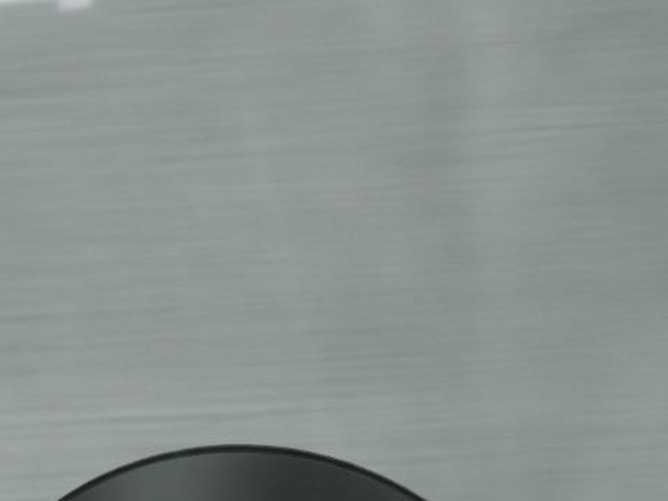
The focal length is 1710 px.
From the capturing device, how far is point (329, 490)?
0.15 metres

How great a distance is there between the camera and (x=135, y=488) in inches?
6.00

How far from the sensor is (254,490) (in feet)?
0.50

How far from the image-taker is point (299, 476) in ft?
0.50

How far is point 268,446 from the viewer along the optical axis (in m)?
0.15
